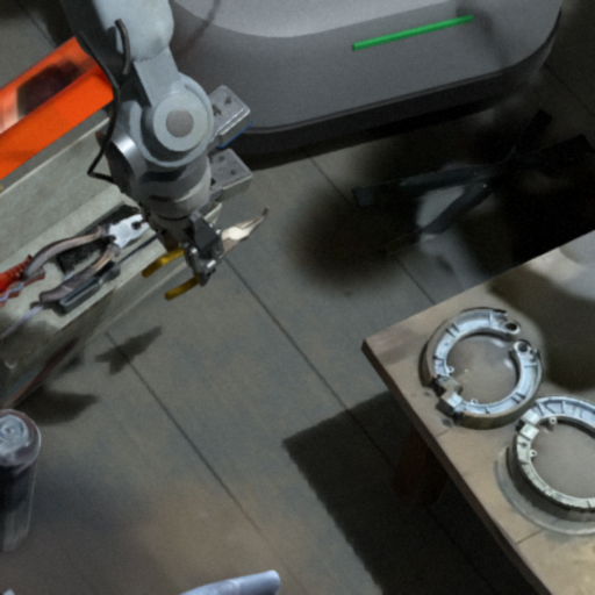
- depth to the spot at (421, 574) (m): 2.54
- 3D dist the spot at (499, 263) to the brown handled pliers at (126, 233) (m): 0.46
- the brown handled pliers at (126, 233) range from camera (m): 2.71
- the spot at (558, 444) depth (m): 2.38
